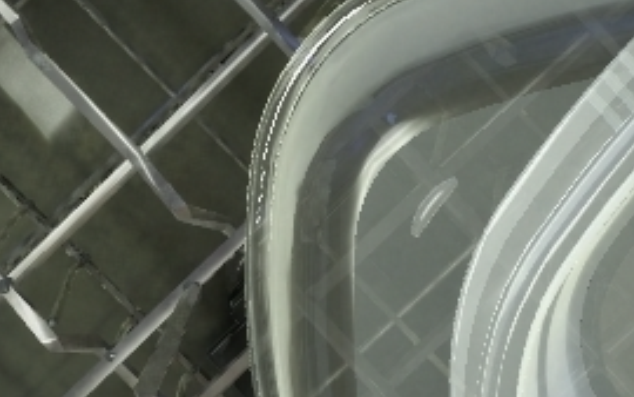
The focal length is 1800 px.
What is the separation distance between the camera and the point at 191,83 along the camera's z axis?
0.690 m

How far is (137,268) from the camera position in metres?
0.776

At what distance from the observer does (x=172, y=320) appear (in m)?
0.366

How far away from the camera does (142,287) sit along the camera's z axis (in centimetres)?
77.7

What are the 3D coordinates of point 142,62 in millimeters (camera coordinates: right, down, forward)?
(-67, -52, 688)

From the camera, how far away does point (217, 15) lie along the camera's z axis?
763mm

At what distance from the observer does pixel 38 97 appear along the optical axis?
0.762 metres

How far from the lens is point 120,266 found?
77.5 cm

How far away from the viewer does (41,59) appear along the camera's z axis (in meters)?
0.383

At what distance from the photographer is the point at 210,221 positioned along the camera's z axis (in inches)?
15.34
